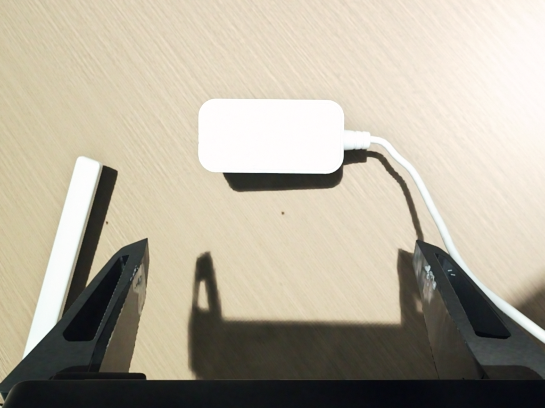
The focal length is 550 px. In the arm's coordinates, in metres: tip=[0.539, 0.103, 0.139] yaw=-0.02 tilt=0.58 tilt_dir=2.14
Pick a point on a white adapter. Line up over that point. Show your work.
White adapter: at (262, 121)
Going straight down, the gripper lands at: (337, 229)
Gap right in the picture ~ -0.017 m
Gap up in the picture ~ 0.046 m
Picture right, in the arm's axes = (cos(yaw), sin(yaw)) = (cos(-0.02), sin(-0.02)) = (1.000, -0.020)
Picture up, in the arm's axes = (-sin(yaw), cos(yaw)) = (0.020, 1.000)
Move = gap right * picture right + gap up * picture up = -0.017 * (1.000, -0.020) + 0.046 * (0.020, 1.000) = (-0.016, 0.046) m
Goal = tip + move = (0.539, 0.103) + (-0.016, 0.046) = (0.523, 0.149) m
Length of the move = sqrt((-0.016)**2 + 0.046**2) = 0.049 m
Lined up already (within 0.02 m)? 0.049 >= 0.02, so no
